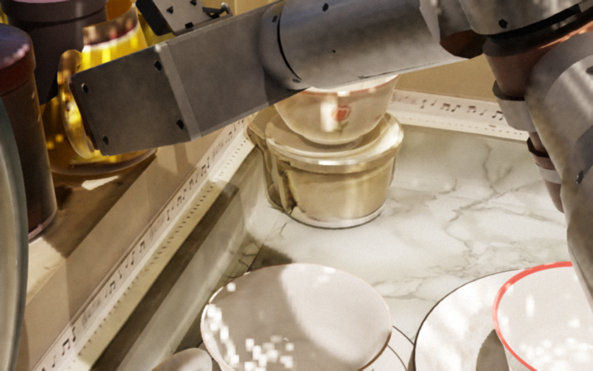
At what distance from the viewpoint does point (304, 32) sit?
0.390 meters

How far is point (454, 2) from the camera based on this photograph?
0.336 meters

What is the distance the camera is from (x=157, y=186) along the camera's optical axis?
601mm

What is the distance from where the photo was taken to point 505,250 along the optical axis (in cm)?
69.5

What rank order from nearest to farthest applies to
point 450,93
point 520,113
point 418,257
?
point 520,113 → point 418,257 → point 450,93

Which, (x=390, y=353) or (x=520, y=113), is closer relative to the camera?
(x=520, y=113)

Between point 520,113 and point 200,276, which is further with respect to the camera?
point 200,276

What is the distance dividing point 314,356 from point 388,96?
21.0 centimetres

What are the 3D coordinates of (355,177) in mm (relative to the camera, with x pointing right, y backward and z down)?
(45, -691, -6)

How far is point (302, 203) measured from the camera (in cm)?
71.4

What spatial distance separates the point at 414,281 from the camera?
66.3 cm

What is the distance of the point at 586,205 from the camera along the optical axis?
0.689 feet

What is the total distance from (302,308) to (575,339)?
6.82 inches

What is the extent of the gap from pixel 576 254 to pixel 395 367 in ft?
1.219

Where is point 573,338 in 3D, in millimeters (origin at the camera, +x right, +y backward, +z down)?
(174, -575, 96)

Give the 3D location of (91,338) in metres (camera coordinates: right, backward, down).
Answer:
(-0.120, -0.535, 0.089)

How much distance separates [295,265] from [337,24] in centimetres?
23.6

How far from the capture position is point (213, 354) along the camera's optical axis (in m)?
0.507

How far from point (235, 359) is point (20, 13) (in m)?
0.239

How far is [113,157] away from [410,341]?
0.720 ft

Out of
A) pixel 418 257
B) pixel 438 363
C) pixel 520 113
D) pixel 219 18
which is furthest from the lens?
pixel 418 257

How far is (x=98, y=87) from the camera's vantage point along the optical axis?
43.4cm

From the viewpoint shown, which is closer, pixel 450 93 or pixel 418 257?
pixel 418 257
